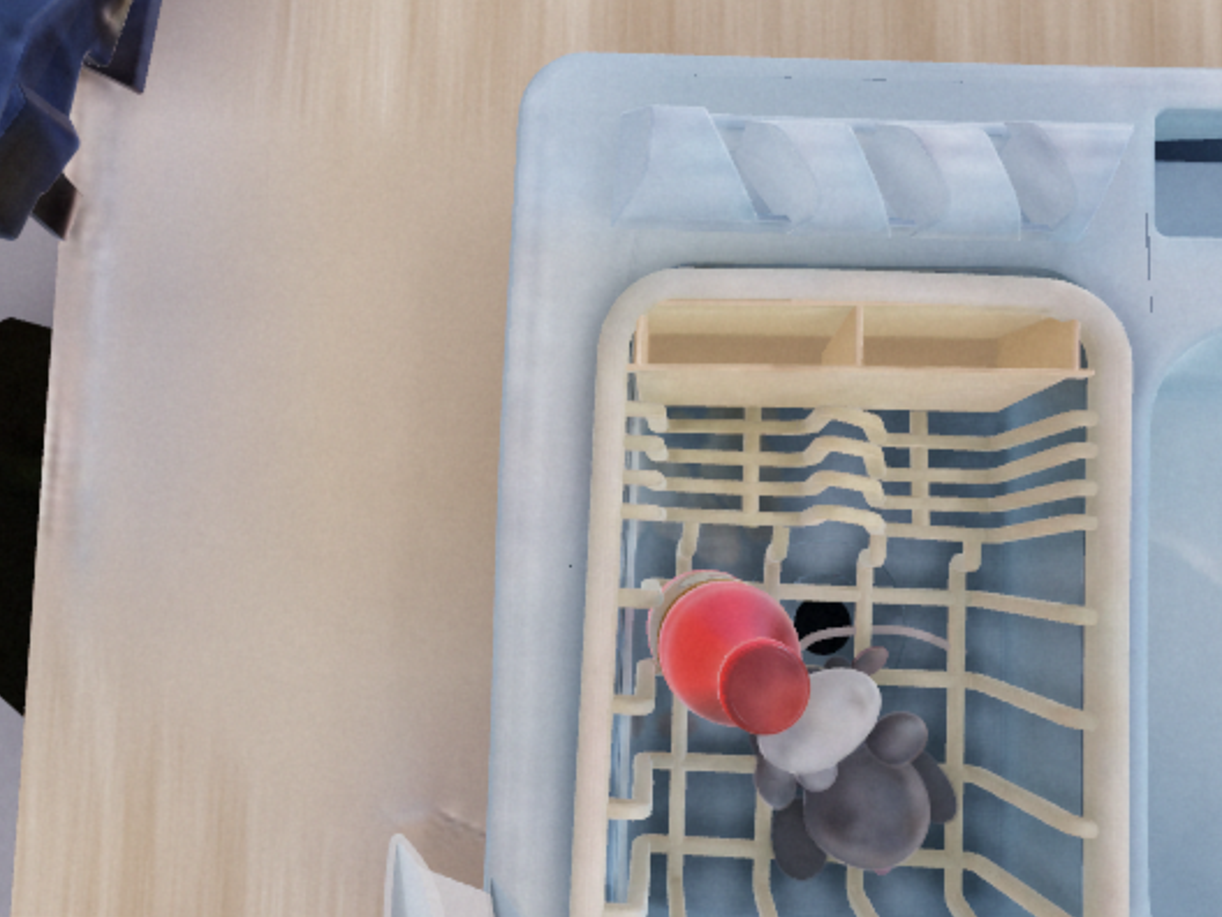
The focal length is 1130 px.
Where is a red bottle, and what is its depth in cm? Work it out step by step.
Pixel: (711, 612)
Endpoints: (699, 715), (762, 590)
Size in pixels = √((762 - 699)² + (715 - 590)²) = 140 px
True size ≈ 3.3 cm
Distance from the camera = focal length × true size / size in pixels = 1130 × 3.3 / 140 = 26.6 cm
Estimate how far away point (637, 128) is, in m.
0.29
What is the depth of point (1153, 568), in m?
0.34
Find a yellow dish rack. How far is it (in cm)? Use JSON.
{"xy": [852, 346], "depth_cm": 28.5}
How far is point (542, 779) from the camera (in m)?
0.28
